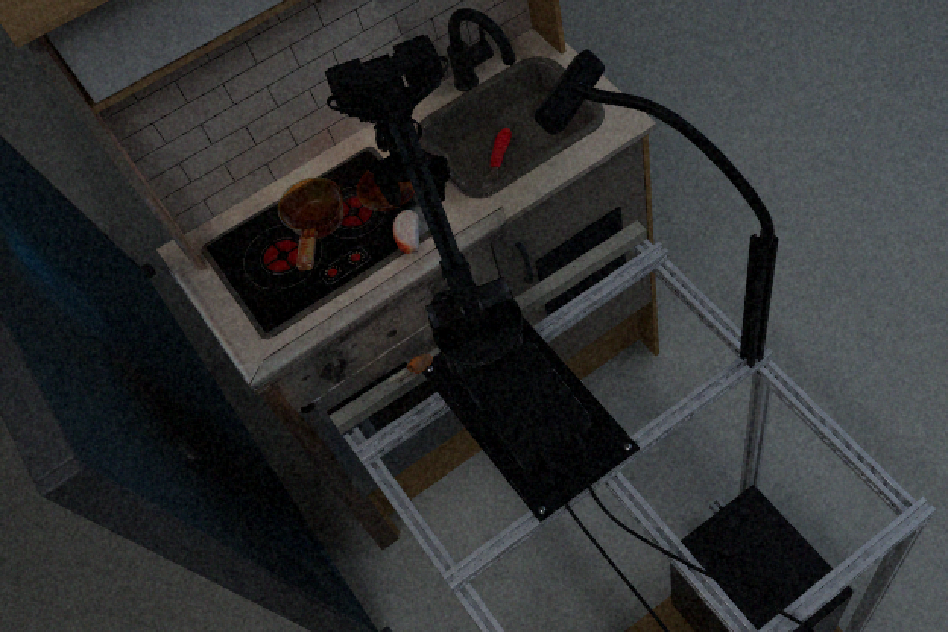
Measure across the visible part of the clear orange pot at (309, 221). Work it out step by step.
Real size ≈ 7.2 cm
Edges: (284, 224), (339, 224)
Apparent size = 339 − 284 = 55 px
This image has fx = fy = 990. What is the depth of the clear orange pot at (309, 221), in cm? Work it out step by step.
Depth = focal length × real size ÷ apparent size = 990 × 7.2 ÷ 55 = 129.6 cm
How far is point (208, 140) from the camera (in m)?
1.299
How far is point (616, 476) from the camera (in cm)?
114.3
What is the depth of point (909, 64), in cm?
226.7
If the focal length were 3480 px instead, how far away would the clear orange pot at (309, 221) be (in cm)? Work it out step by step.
Depth = focal length × real size ÷ apparent size = 3480 × 7.2 ÷ 55 = 455.6 cm
